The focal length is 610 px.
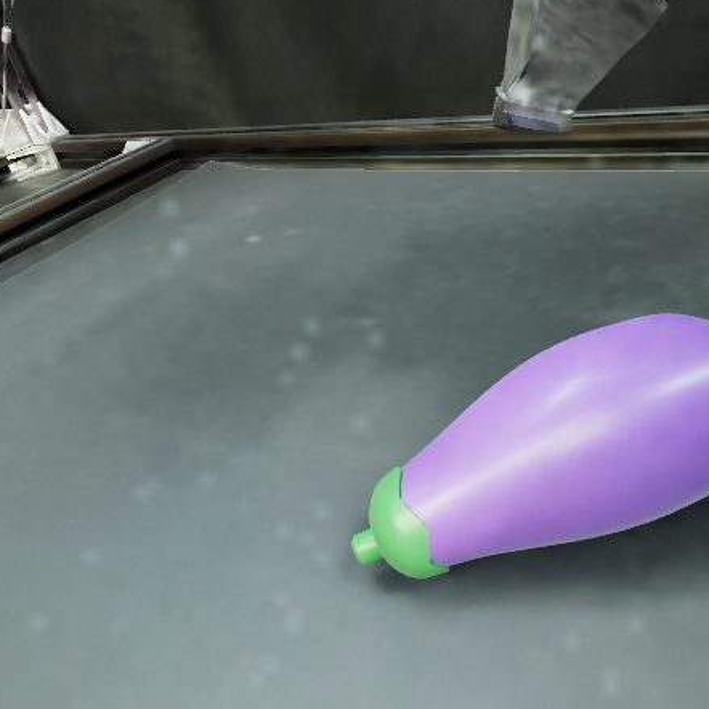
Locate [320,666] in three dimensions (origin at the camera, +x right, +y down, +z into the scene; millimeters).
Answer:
(-6, 55, 102)

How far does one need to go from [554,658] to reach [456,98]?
0.30 meters

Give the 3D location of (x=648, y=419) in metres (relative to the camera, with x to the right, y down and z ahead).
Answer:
(0.046, 0.010, 0.096)

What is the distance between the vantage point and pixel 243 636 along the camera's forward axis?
4.32 inches

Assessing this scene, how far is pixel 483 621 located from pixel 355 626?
0.02 metres

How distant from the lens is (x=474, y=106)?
0.33 meters

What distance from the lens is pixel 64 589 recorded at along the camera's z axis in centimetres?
12.7

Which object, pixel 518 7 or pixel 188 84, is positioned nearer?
pixel 518 7

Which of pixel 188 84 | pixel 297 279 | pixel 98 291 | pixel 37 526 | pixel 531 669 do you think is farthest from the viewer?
pixel 188 84

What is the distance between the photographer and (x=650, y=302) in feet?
0.60

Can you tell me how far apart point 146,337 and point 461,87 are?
215 mm

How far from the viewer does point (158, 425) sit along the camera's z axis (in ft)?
0.57

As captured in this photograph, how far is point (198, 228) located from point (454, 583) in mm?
244

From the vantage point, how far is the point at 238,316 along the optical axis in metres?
0.22

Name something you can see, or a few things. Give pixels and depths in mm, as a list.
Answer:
- purple eggplant (605, 398): 98 mm

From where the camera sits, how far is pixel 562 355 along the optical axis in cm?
10.7

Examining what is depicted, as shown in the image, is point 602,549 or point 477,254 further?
point 477,254

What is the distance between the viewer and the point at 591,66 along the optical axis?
0.11 meters
